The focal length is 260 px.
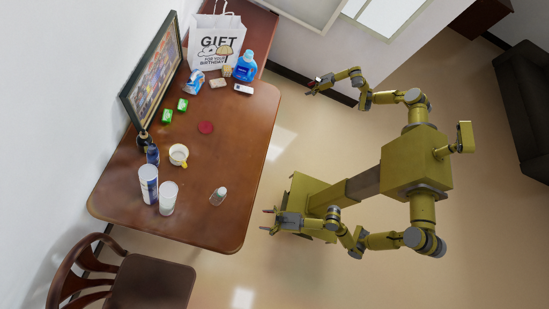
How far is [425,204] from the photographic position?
1.169 meters

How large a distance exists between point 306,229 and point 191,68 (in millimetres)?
1473

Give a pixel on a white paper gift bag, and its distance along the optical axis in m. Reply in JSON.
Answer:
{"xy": [218, 42], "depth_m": 1.591}

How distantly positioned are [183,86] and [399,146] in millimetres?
1301

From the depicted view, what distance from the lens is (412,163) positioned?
1264 millimetres

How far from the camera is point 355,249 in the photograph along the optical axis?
1.311m

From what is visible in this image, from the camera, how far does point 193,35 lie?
1.542m

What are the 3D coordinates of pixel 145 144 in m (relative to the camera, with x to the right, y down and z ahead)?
(-0.654, -0.050, 1.326)

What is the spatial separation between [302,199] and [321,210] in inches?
8.24

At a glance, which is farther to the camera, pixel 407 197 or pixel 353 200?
pixel 353 200

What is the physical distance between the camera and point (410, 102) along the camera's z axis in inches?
57.94

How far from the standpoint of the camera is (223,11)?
1513 millimetres

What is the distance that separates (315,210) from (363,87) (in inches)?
39.93

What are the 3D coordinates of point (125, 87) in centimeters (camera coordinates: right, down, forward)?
(-66.1, -29.8, 116.3)

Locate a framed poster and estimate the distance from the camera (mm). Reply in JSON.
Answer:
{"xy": [165, 61], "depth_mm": 1494}

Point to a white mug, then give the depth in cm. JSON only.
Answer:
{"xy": [180, 154], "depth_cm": 148.4}

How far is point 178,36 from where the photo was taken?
1.558 m

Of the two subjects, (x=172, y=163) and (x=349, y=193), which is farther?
(x=349, y=193)

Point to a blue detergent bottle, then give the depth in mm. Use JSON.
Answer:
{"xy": [241, 74], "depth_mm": 1796}

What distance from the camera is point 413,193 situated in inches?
48.03

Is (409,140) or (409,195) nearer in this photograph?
(409,195)

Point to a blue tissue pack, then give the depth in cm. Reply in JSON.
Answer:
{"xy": [193, 85], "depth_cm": 160.9}
